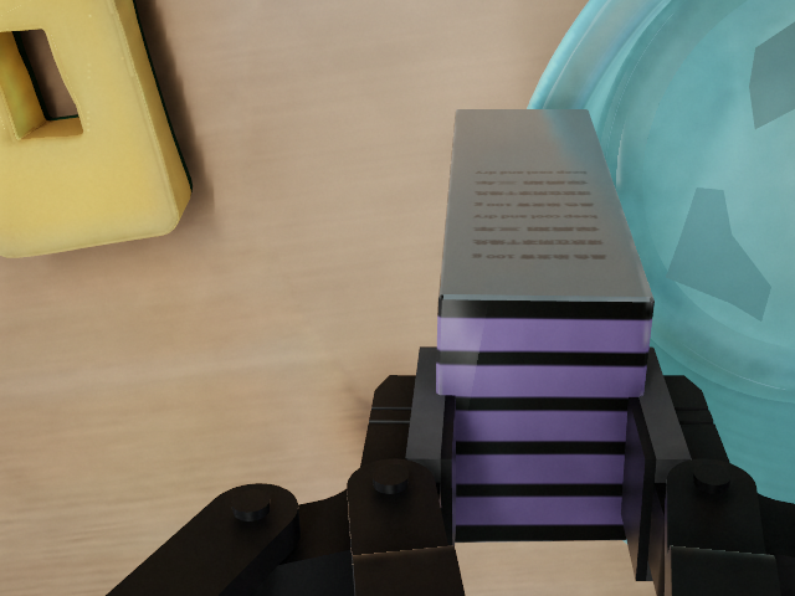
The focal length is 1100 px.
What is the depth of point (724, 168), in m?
0.366
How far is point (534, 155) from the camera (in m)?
0.226
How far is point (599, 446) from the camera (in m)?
0.175
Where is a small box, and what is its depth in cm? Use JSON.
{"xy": [584, 306], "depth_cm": 16.5}
